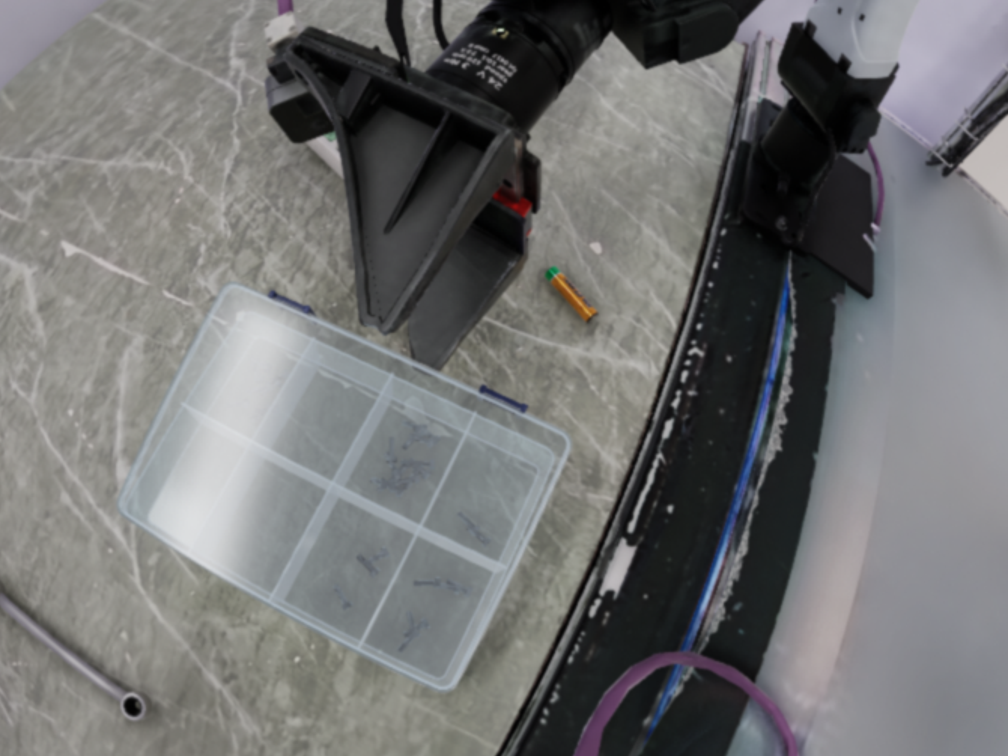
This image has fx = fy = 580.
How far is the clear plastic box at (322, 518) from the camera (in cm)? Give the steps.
Physical size ≈ 13.5 cm
Opposite edges: (276, 611), (403, 355)
Size in the image = √((403 − 276)² + (611 − 355)²) = 286 px
Distance from the camera = focal length × physical size ÷ size in the image = 580 × 13.5 ÷ 286 = 27.4 cm
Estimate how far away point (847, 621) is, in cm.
29.2
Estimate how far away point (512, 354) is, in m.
0.347
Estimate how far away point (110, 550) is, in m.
0.296
